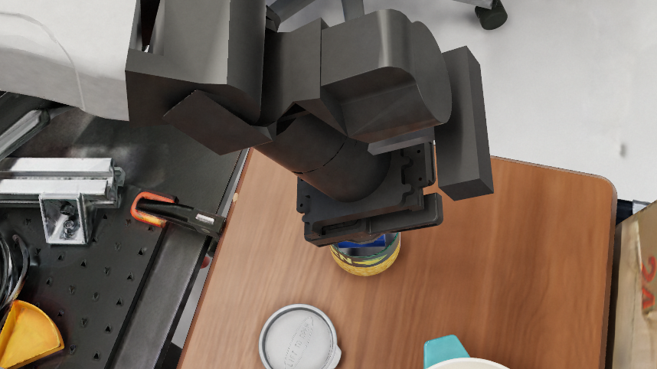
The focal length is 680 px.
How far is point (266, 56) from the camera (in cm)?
37.5
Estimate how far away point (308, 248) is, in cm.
61.7
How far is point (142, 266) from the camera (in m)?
0.657
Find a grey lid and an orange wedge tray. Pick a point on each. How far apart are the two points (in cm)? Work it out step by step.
Grey lid: pixel (299, 357), depth ≈ 57.3 cm
Orange wedge tray: pixel (38, 337), depth ≈ 62.8 cm
Gap across the image ≈ 24.4 cm
Depth gap = 62.8 − 57.3 = 5.5 cm
Total distance = √(gap across the image² + depth gap²) = √(24.4² + 5.5²) = 25.0 cm
